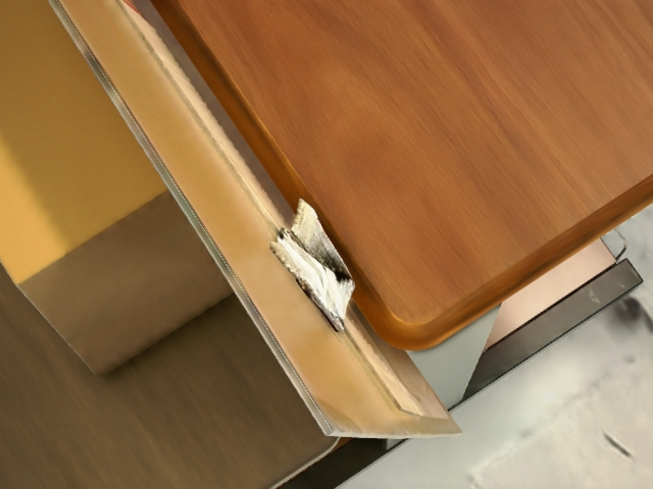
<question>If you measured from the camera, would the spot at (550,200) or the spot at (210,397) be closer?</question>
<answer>The spot at (550,200)</answer>
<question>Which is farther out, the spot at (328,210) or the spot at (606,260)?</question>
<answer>The spot at (606,260)</answer>
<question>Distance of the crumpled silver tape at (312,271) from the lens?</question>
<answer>68.0 centimetres</answer>
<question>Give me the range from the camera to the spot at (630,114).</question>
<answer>72.9 centimetres</answer>
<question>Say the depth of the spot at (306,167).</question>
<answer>72.6 centimetres</answer>
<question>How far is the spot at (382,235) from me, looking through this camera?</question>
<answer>71.8 centimetres</answer>
